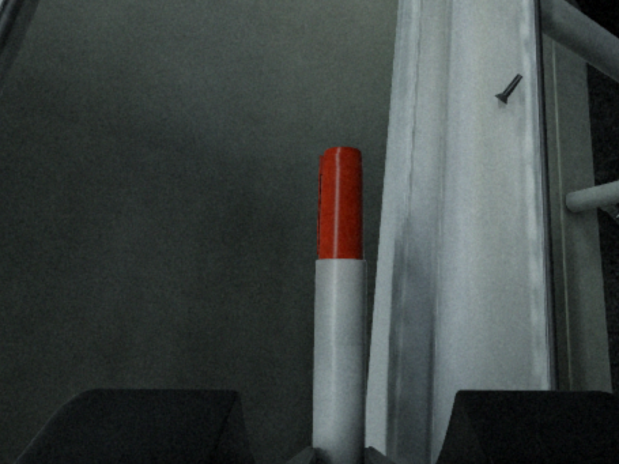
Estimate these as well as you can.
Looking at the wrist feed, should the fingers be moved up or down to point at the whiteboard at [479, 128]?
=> Up.
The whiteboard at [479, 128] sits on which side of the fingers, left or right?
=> Right.
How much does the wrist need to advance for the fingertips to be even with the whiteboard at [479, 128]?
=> 5.1 inches.
